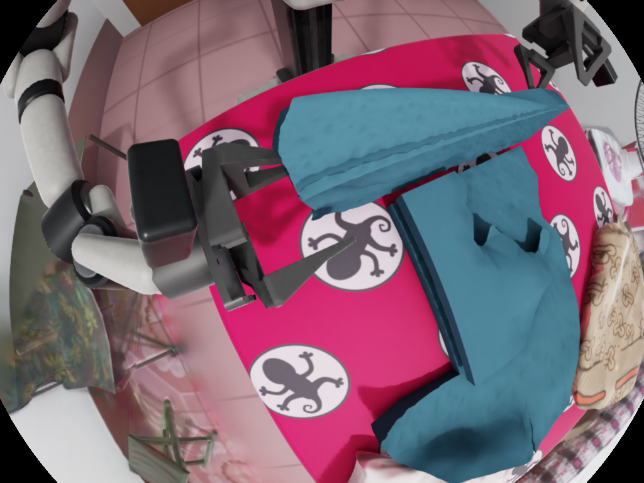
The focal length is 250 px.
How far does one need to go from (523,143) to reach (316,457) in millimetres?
588

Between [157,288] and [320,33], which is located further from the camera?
[320,33]

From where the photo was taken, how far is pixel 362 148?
0.15 m

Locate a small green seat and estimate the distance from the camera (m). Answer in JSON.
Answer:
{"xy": [149, 460], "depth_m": 0.485}

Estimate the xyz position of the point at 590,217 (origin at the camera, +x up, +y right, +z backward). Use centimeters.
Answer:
(4.7, 53.2, -27.6)

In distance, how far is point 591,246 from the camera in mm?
271

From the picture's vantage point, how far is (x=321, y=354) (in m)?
0.28

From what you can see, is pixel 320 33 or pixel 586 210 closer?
pixel 586 210

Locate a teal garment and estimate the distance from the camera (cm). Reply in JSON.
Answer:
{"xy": [495, 404], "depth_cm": 23.4}

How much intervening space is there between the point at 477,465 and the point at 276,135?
0.41 m

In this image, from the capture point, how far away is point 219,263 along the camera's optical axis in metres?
0.15

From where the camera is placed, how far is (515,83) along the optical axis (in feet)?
1.00

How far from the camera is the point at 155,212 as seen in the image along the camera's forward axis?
0.224 feet

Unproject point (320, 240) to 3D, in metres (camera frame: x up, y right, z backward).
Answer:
(0.001, -0.002, -0.287)

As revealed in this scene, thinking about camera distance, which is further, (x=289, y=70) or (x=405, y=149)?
(x=289, y=70)

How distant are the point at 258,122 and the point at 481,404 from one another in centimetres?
50.0

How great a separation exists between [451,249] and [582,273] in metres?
0.35

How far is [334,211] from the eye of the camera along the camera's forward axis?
253mm

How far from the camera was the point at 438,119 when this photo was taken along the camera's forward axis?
0.472 feet
